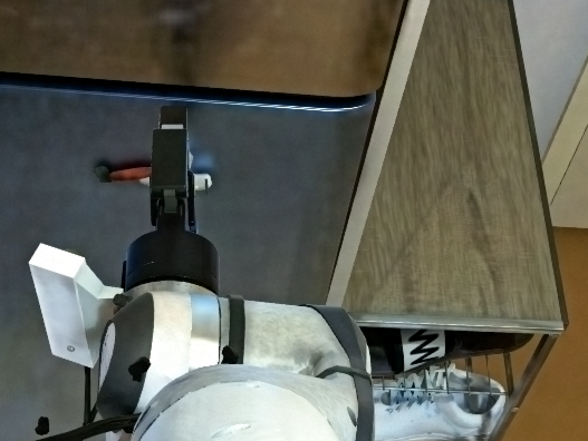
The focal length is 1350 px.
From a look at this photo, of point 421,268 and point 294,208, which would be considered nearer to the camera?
point 294,208

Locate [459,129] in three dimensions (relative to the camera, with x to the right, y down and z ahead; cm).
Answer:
(23.7, -13.1, 193.8)

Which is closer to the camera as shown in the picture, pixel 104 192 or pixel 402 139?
pixel 104 192

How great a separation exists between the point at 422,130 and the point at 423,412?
1.422 ft

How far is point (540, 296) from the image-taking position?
69.93 inches

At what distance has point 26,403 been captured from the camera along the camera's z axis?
158.0cm

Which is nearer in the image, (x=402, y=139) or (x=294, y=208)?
(x=294, y=208)

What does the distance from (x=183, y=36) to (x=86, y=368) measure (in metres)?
0.287

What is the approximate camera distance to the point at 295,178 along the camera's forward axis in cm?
125.4

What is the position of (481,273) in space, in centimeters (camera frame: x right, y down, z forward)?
(25.0, 7.0, 178.9)

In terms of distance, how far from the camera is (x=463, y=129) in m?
1.939

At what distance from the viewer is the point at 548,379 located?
2.452 meters

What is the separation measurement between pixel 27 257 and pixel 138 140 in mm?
217

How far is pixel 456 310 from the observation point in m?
1.749

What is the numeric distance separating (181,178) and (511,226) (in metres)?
0.889

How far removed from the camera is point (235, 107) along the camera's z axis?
1.174 m

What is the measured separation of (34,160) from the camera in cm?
122.8
